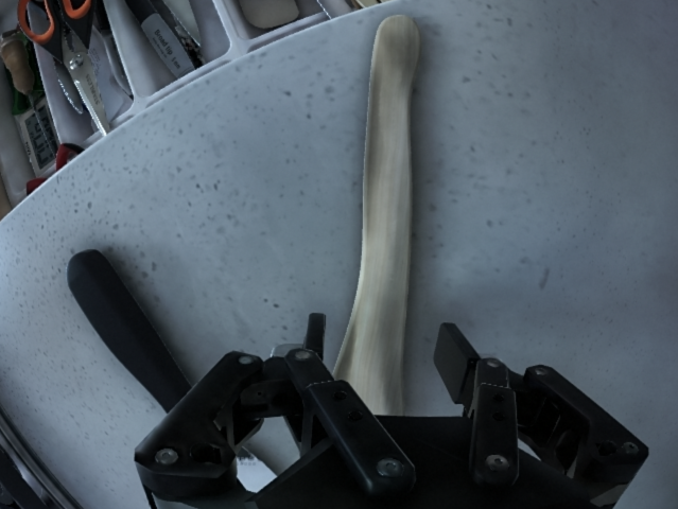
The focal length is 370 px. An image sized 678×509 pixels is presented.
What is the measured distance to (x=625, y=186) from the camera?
6.68 inches

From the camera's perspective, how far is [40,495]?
27.2 cm

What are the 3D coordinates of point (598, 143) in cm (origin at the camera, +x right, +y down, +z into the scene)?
(14.6, -6.3, 16.4)

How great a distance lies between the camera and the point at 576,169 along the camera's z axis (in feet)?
0.551

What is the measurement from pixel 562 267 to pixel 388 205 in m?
0.108

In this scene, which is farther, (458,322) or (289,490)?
(458,322)

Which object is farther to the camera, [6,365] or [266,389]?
[6,365]

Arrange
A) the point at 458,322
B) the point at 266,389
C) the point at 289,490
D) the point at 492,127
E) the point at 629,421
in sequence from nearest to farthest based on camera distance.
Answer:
the point at 289,490 < the point at 266,389 < the point at 492,127 < the point at 458,322 < the point at 629,421

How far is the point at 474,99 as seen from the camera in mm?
160

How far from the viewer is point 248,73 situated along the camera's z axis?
157 millimetres

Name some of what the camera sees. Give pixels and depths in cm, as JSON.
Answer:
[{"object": "wooden utensil", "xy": [377, 325], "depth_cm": 17.9}, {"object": "black handled knife", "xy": [87, 286], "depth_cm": 16.0}, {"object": "orange handled scissors", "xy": [59, 47], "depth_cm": 22.5}, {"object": "ice pick", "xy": [21, 79], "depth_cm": 24.8}]

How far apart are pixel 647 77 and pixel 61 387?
445 mm

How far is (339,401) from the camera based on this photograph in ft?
0.293

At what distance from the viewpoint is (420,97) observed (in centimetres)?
16.0

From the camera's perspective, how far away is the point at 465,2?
0.148 m

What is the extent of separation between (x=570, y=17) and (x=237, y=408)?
249 mm

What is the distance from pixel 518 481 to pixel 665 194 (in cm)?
22.0

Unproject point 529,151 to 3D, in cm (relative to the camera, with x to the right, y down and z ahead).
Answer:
(9.8, -5.3, 16.6)
